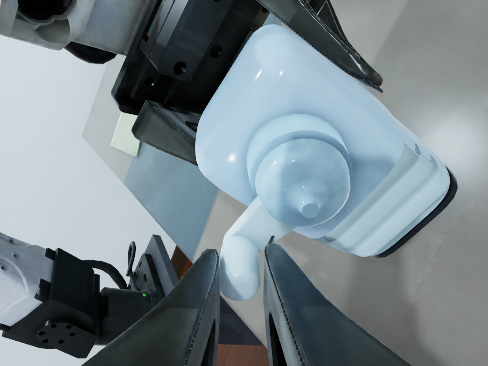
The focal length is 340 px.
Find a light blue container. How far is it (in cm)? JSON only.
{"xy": [280, 139], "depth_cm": 9.0}
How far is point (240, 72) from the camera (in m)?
0.112
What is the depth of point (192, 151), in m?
0.152
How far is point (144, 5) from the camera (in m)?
0.159
